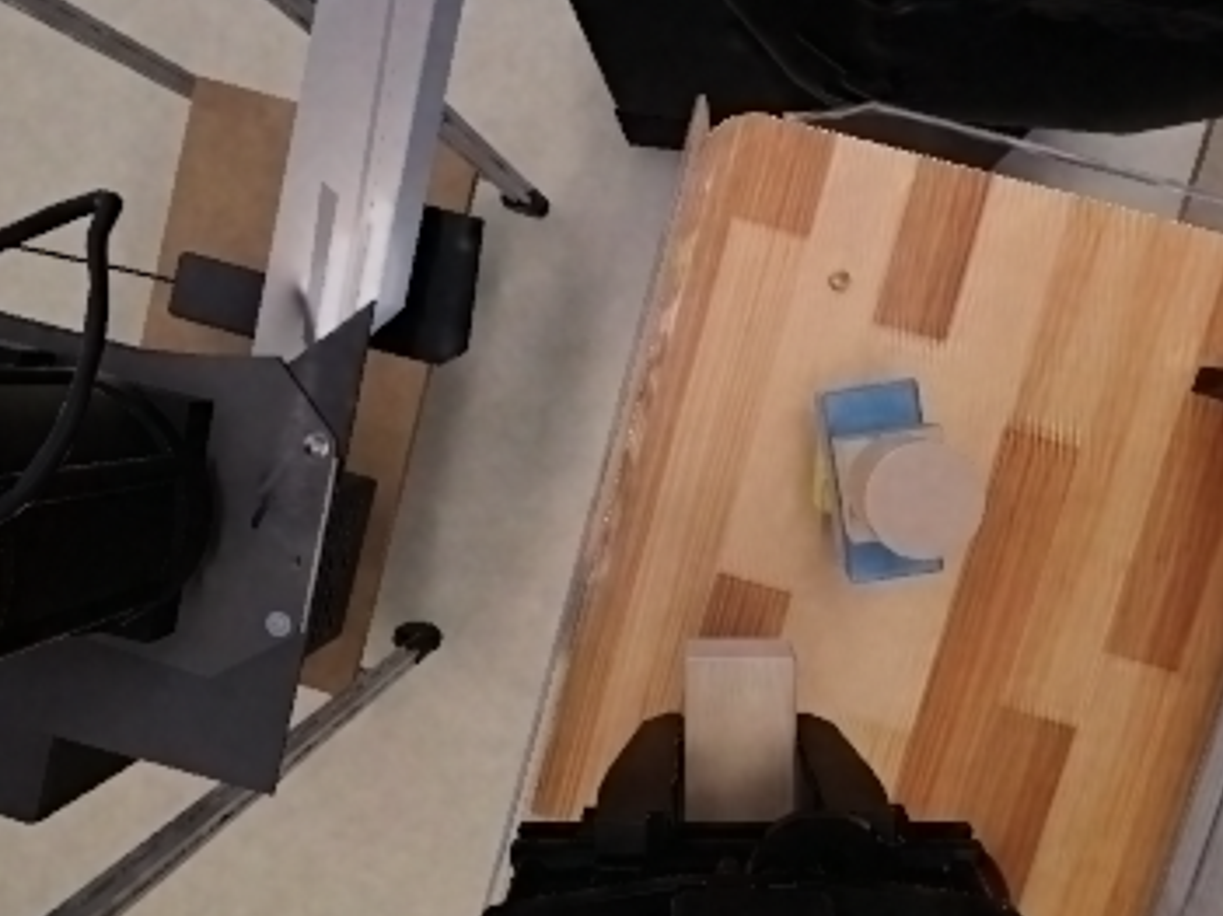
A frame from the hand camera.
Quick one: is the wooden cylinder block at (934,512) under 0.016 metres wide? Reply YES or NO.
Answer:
NO
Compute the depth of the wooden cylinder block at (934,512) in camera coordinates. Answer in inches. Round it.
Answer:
It's about 7 inches away.
